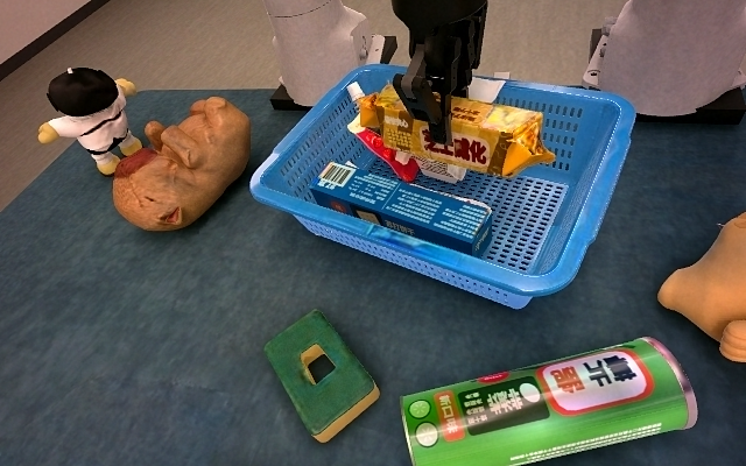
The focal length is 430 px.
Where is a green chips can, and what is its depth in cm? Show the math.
Pixel: (537, 395)
Edges: (406, 442), (678, 379)
Size in pixels = sqrt((678 - 406)^2 + (442 - 379)^2) = 279 px
True size ≈ 19.8 cm
Depth = focal length * true size / size in pixels = 430 * 19.8 / 279 = 30.5 cm
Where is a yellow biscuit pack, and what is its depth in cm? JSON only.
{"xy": [507, 141], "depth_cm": 37.4}
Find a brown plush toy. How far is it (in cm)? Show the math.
Pixel: (210, 136)
Edges: (128, 220), (234, 105)
Size in pixels = sqrt((234 - 128)^2 + (220 - 105)^2) = 156 px
True size ≈ 20.3 cm
Depth = focal length * true size / size in pixels = 430 * 20.3 / 156 = 56.0 cm
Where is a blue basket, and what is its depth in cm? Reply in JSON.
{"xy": [611, 119], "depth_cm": 43.9}
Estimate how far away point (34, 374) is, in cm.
50.0
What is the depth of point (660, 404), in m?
0.300
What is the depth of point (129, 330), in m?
0.513
